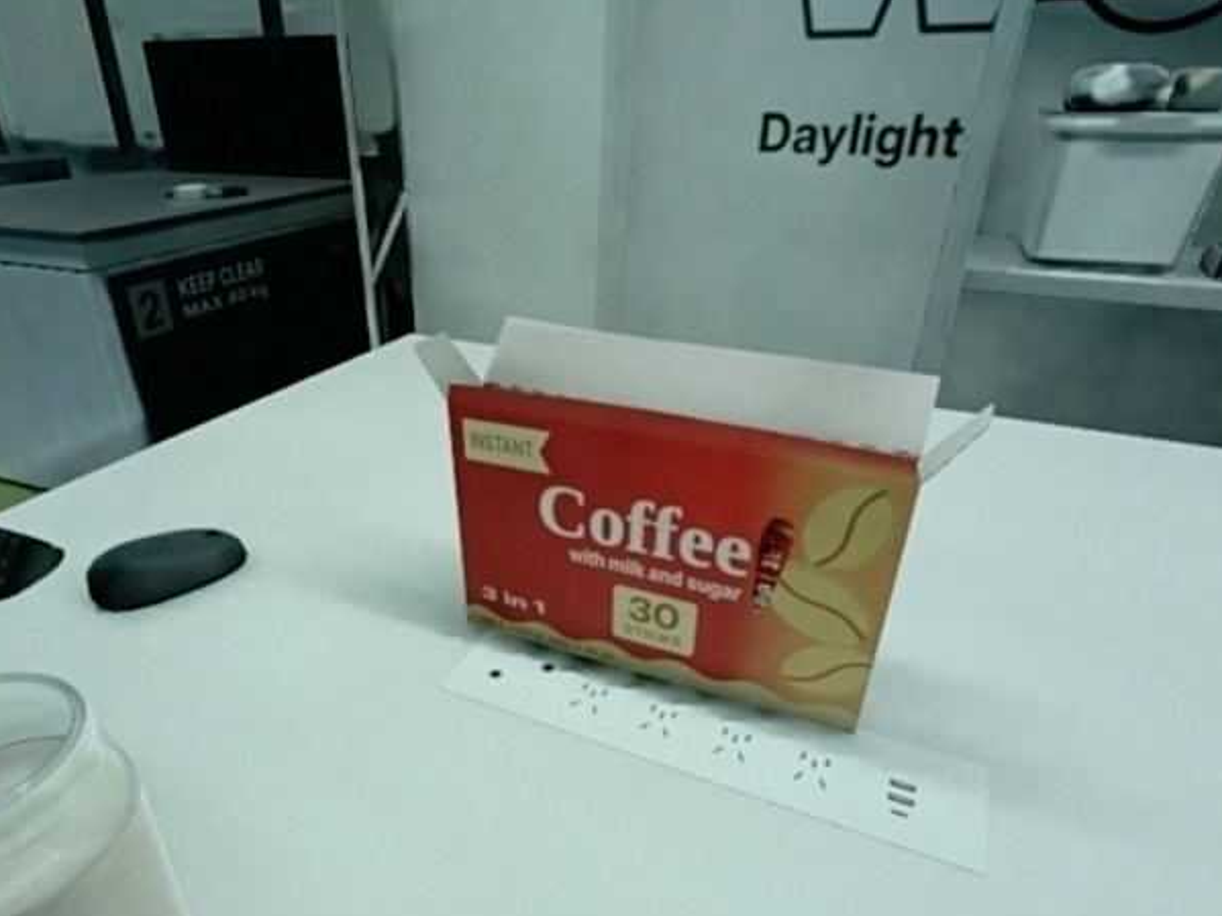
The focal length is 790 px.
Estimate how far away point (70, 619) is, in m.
0.530
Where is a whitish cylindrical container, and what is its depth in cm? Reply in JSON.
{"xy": [13, 831], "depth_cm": 18.7}
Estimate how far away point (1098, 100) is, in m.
1.508
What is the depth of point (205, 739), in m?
0.432
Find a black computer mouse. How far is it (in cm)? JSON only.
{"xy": [113, 582], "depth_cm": 52.6}
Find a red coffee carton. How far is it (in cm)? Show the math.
Location: (662, 504)
Opposite edges: (449, 425), (901, 557)
Span in pixels = sqrt((901 - 449)^2 + (557 - 425)^2) = 471 px
Physical span ≈ 24.3 cm
Depth = focal length * physical span / span in pixels = 790 * 24.3 / 471 = 40.8 cm
